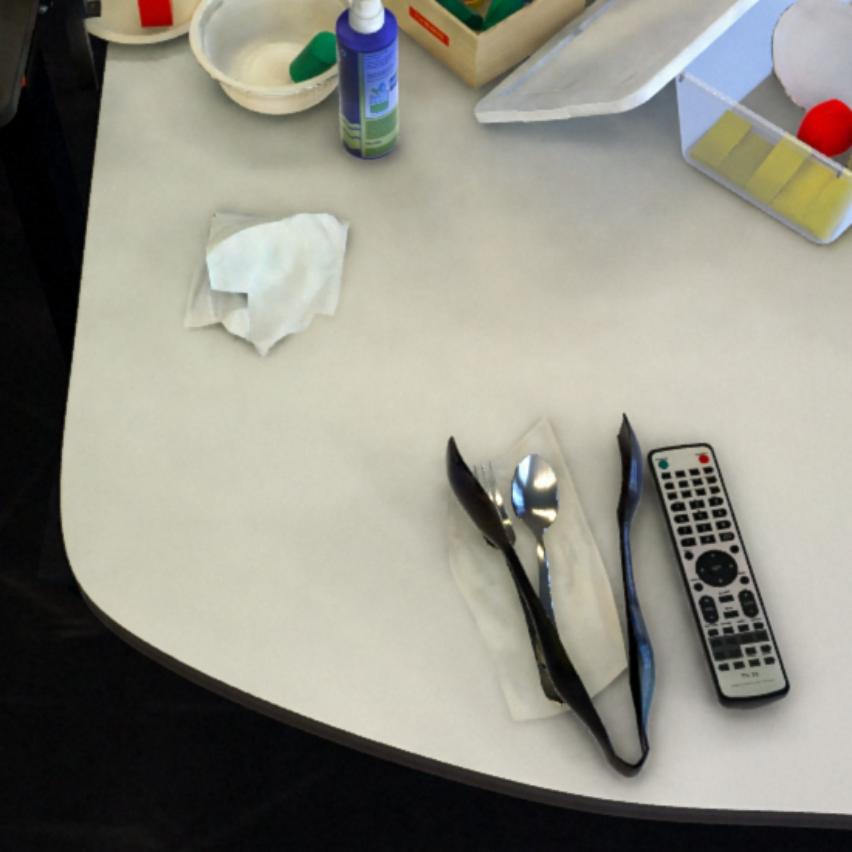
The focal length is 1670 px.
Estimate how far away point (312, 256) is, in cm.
136.8
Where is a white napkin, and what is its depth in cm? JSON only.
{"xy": [264, 261], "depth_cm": 135.8}
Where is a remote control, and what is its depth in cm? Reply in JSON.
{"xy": [748, 635], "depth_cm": 113.9}
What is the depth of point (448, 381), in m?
1.301
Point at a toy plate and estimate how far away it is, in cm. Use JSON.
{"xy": [845, 54], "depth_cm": 143.8}
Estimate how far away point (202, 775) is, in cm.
190.8
